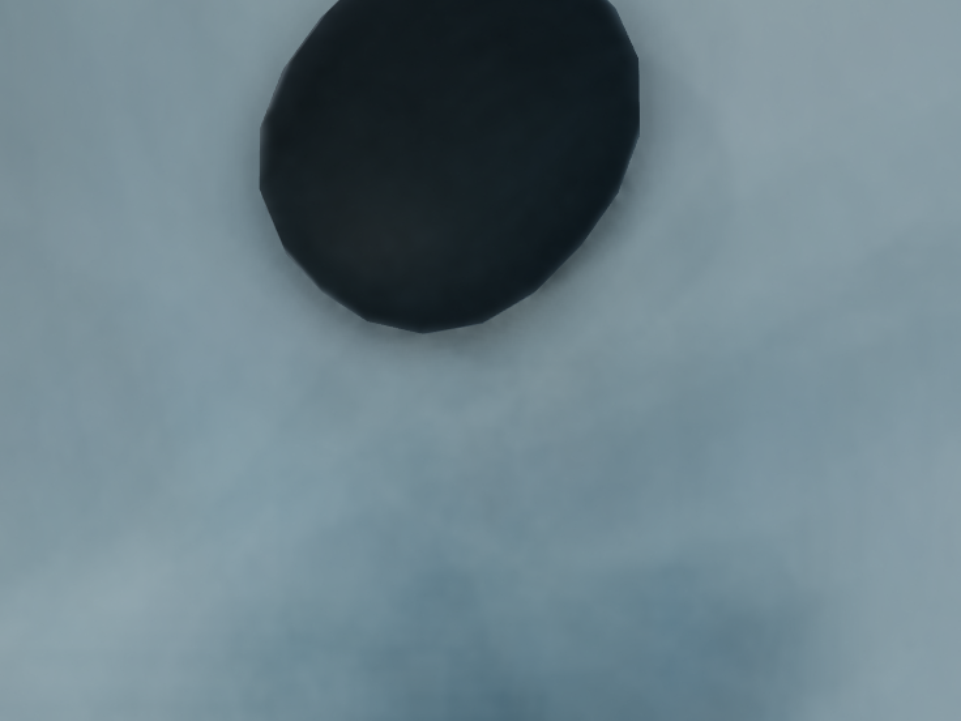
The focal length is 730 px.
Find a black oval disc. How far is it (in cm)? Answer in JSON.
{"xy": [417, 169], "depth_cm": 9.4}
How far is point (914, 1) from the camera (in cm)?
12.4
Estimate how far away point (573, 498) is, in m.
0.121
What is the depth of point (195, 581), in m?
0.121
